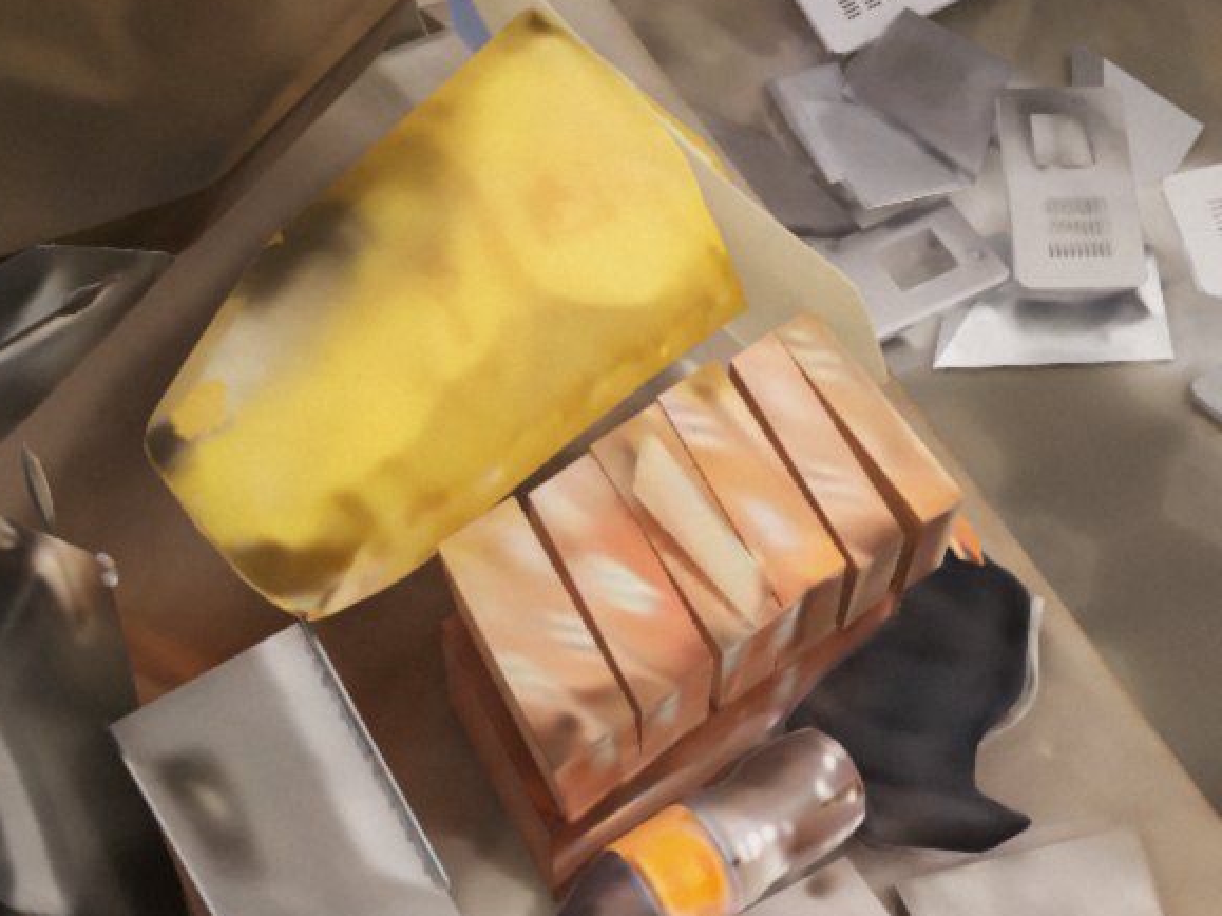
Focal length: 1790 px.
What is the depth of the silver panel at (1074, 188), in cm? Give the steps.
Physical size ≈ 13.9 cm
Endpoints: (1006, 196), (1133, 182)
Apparent size = √((1133 − 1006)² + (196 − 182)²) = 128 px
Distance from the camera = focal length × physical size / apparent size = 1790 × 13.9 / 128 = 194.4 cm
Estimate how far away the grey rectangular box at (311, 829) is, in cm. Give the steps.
Physical size ≈ 9.3 cm
Endpoints: (198, 891), (396, 783)
Apparent size = √((396 − 198)² + (891 − 783)²) = 226 px
Distance from the camera = focal length × physical size / apparent size = 1790 × 9.3 / 226 = 73.7 cm
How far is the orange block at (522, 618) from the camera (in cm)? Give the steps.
Physical size ≈ 13.1 cm
Endpoints: (473, 521), (611, 789)
Apparent size = √((611 − 473)² + (789 − 521)²) = 301 px
Distance from the camera = focal length × physical size / apparent size = 1790 × 13.1 / 301 = 77.9 cm
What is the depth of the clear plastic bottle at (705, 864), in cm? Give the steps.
Physical size ≈ 5.6 cm
Endpoints: (668, 808), (738, 913)
Apparent size = √((738 − 668)² + (913 − 808)²) = 126 px
Distance from the camera = focal length × physical size / apparent size = 1790 × 5.6 / 126 = 79.6 cm
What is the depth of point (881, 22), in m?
2.19
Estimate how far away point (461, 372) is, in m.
0.80
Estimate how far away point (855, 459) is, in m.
0.78
